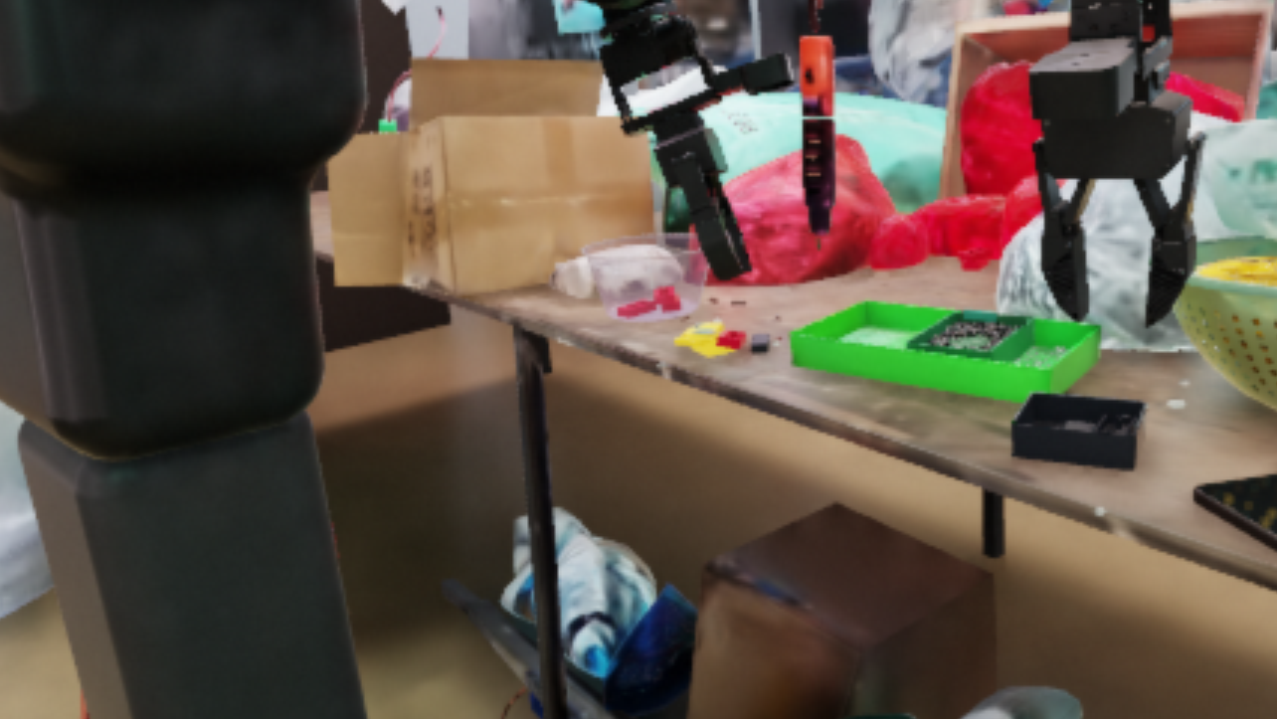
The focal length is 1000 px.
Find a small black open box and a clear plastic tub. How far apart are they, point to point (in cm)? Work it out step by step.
Small black open box: pixel (1036, 440), depth ≈ 70.3 cm
Clear plastic tub: pixel (628, 267), depth ≈ 114.0 cm
Offset in the image plane ≈ 35.2 cm
Depth offset = 114.0 − 70.3 = 43.7 cm
Distance = √(offset in the image plane² + depth offset²) = √(35.2² + 43.7²) = 56.1 cm
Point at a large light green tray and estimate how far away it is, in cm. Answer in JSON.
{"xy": [821, 347], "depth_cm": 93.4}
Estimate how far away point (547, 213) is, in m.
1.405
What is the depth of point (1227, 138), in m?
0.888
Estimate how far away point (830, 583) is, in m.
1.265
